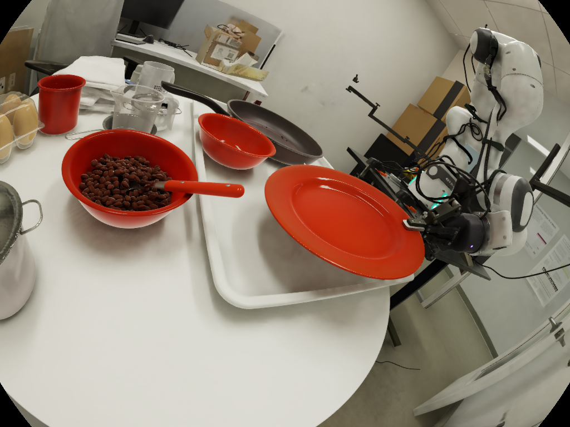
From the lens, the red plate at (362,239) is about 30cm away.
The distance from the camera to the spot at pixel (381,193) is 41cm.
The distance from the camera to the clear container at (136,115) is 26cm.
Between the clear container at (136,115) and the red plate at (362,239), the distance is 37cm.
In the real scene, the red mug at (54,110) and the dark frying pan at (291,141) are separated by 66cm, point to point.
